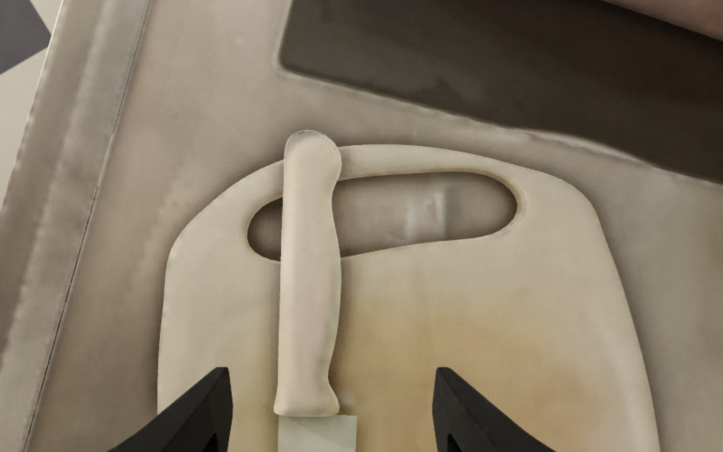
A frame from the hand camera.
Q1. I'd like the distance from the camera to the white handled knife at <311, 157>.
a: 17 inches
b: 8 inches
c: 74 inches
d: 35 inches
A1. b

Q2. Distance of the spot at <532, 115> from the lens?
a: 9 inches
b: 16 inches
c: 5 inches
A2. a

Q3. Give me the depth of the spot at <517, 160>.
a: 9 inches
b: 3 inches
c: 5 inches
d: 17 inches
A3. a

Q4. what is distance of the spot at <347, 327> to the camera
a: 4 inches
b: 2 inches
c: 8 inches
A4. c

